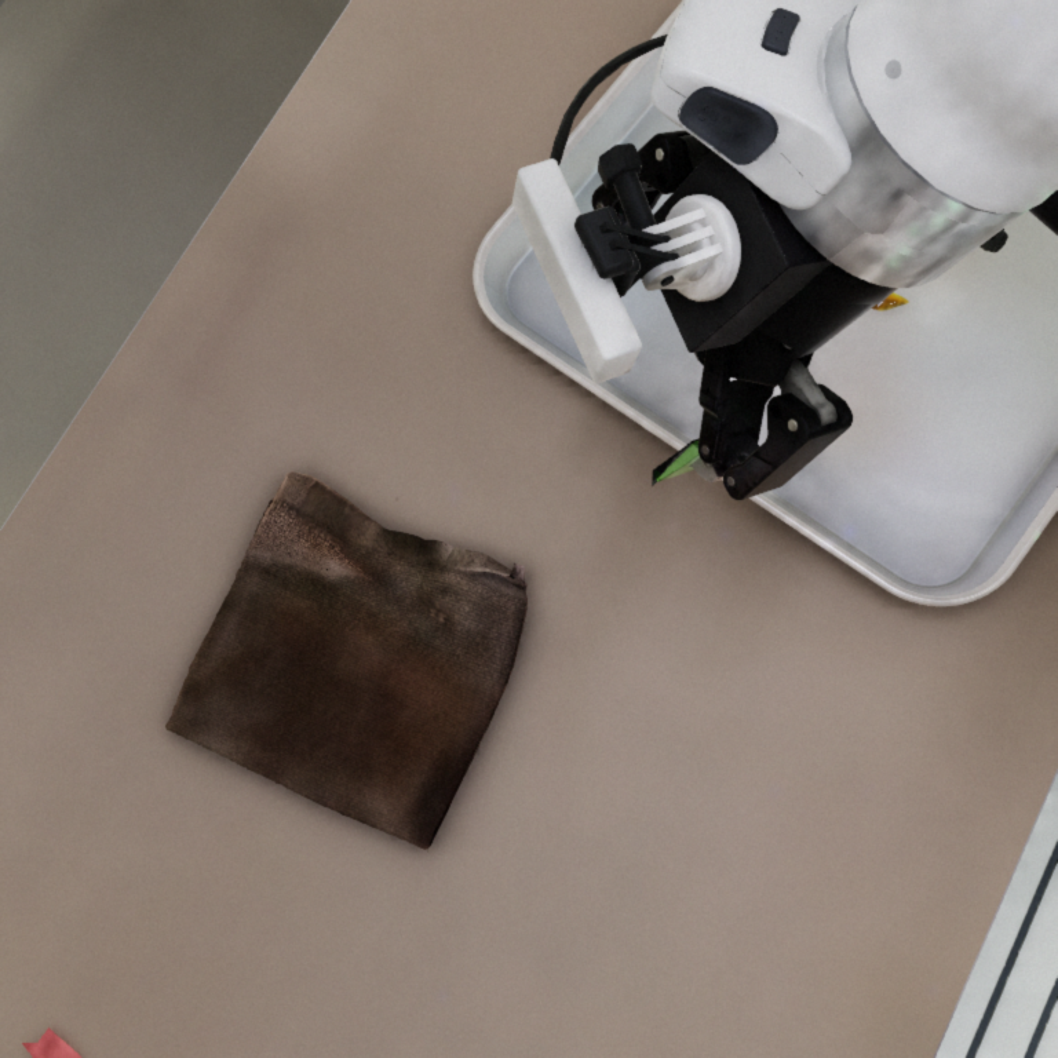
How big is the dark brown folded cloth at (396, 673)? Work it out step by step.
Actual span ≈ 17.0 cm
Edges: (227, 595), (491, 717)
Apparent span = √((491 - 227)² + (717 - 595)²) = 291 px
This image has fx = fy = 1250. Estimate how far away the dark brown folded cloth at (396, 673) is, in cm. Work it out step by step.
Depth = focal length · actual span / apparent span = 1250 · 17.0 / 291 = 73.0 cm
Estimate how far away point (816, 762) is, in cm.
67.5
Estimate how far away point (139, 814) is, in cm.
70.0
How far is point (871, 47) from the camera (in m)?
0.383
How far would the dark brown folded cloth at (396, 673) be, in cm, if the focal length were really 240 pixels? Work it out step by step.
Depth = focal length · actual span / apparent span = 240 · 17.0 / 291 = 14.0 cm
